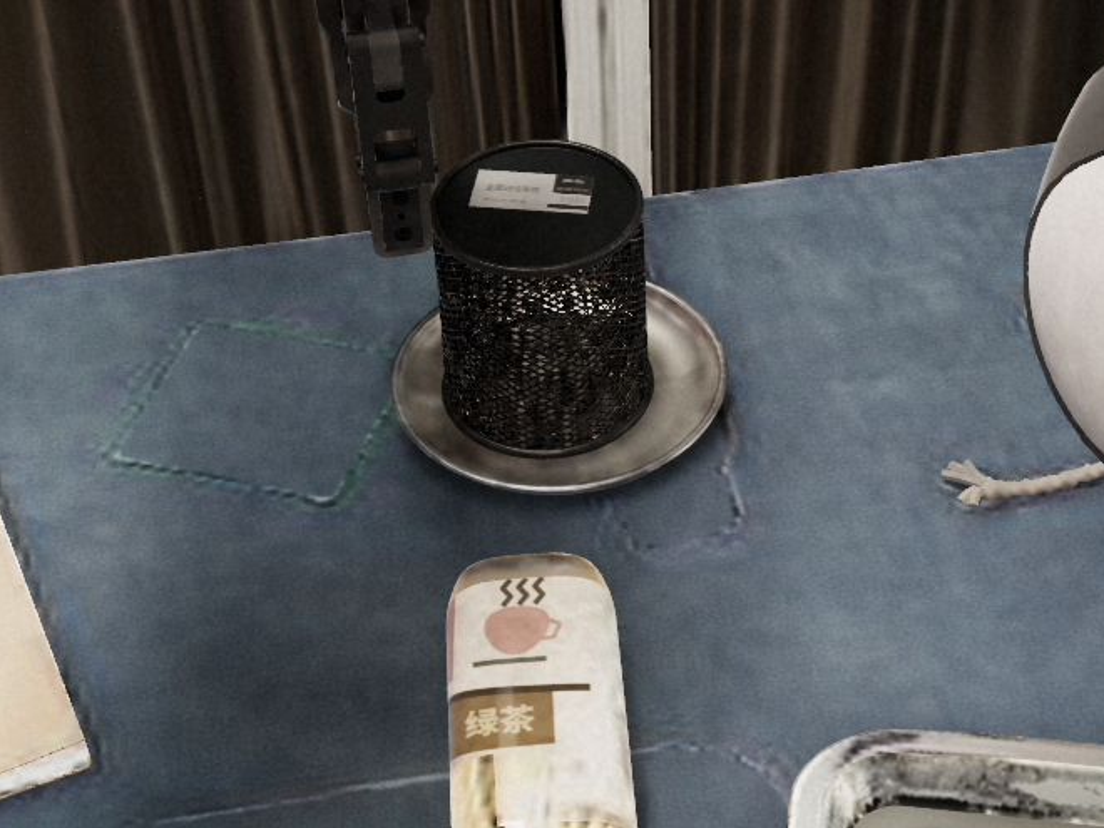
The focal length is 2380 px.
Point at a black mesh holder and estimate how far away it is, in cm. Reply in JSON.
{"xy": [542, 181], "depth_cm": 93.4}
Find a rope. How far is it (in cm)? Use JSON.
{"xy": [954, 472], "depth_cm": 93.2}
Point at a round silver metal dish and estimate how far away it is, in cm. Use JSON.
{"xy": [690, 390], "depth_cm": 98.1}
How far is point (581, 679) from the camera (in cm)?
80.0
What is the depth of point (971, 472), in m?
0.931
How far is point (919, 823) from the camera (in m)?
0.820
